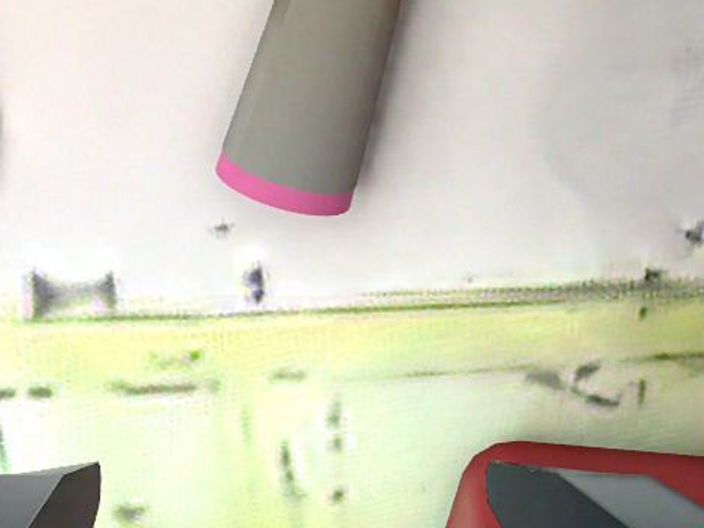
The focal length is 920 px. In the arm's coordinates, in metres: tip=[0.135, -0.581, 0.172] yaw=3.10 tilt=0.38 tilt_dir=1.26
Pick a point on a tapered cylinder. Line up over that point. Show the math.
Tapered cylinder: at (337, 77)
Going straight down, the gripper lands at: (315, 159)
Gap right in the picture ≈ 0.006 m
Gap up in the picture ≈ 0.028 m
Picture right, in the arm's axes = (cos(yaw), sin(yaw)) = (cos(3.10), sin(3.10)) = (-0.999, 0.042)
Picture up, in the arm's axes = (-sin(yaw), cos(yaw)) = (-0.042, -0.999)
Move = gap right × picture right + gap up × picture up = 0.006 × (-0.999, 0.042) + 0.028 × (-0.042, -0.999) = (-0.007, -0.028) m
Goal = tip + move = (0.135, -0.581) + (-0.007, -0.028) = (0.128, -0.609) m
Length of the move = √((-0.007)² + (-0.028)²) = 0.029 m
Already lined up (within 0.02 m)? 0.029 ≥ 0.02, so no
